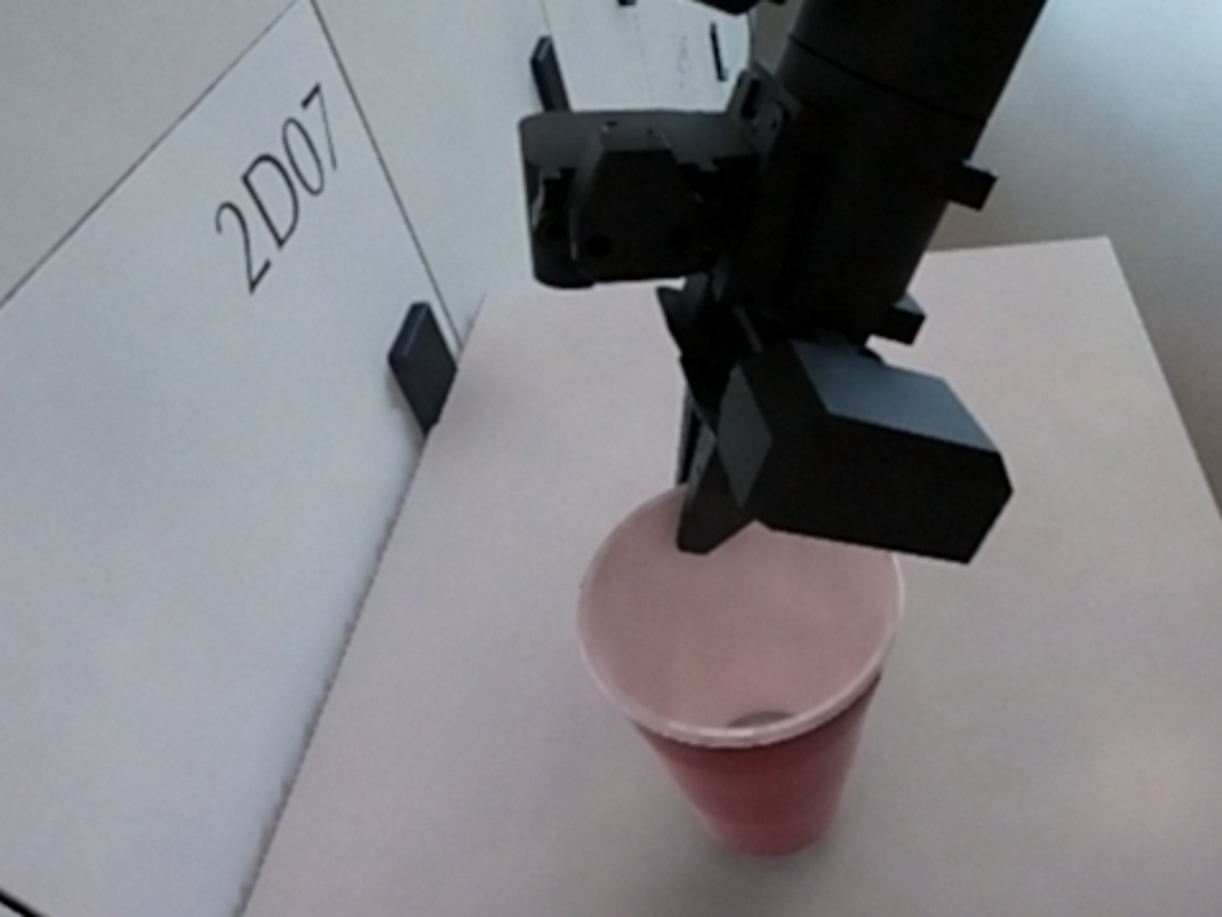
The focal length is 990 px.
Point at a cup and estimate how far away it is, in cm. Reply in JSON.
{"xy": [787, 661], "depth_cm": 36.5}
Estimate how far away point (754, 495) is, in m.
0.21
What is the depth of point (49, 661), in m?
0.30
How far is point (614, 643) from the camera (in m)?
0.31
